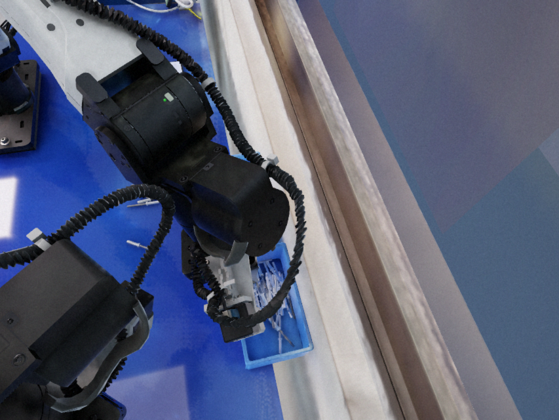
Operator: Tell me which of point 153,257 and point 181,408 sits nearer to the lens. Tell me briefly.
Robot: Point 153,257, it seems.
Operator: Tell me which of point 346,162 and point 70,305 sits nearer to the lens. Tell me briefly.
Robot: Point 70,305, it seems.
Operator: Tell me which of point 201,232 and point 17,189 sits nearer to the lens. Tell me briefly.
Robot: Point 201,232, it seems.
Operator: Let me know the depth of point 362,387. Tell me briefly.
Robot: Depth: 13.8 inches.
